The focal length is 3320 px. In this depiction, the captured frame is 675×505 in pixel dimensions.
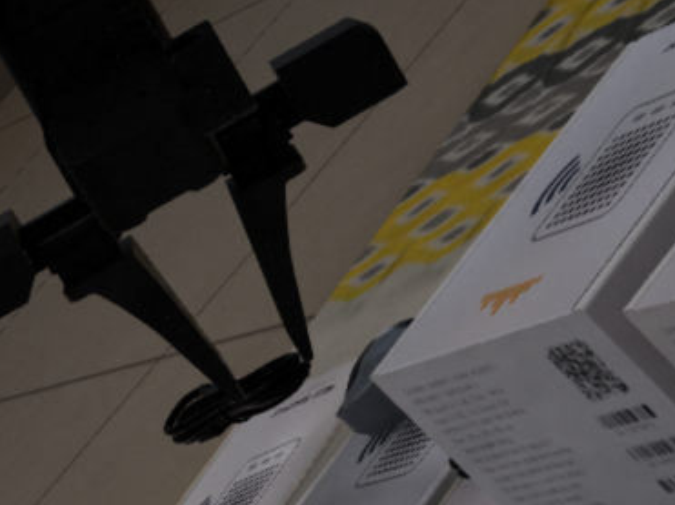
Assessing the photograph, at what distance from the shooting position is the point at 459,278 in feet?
3.48

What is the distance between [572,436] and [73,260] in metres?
0.25

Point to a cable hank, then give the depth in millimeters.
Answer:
(213, 413), 1266 millimeters

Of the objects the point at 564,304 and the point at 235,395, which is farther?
the point at 235,395

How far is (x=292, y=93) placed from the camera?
3.852 feet

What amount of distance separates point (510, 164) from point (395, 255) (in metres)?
0.11

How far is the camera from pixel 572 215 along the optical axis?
102.0cm

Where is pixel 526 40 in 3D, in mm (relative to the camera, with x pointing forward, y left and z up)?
(2455, -140, 157)

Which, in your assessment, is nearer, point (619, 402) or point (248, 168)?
point (619, 402)

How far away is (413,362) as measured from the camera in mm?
1030

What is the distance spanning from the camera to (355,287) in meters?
2.28

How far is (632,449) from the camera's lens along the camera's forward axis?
987 mm

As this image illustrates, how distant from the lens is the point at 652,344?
3.121 ft

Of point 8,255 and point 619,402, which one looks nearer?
point 619,402

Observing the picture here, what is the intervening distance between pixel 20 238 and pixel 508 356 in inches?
10.39

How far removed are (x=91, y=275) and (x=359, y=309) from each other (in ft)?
3.45

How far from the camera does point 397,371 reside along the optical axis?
1040mm

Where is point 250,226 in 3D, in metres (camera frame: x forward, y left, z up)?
(1.192, 0.031, 0.009)
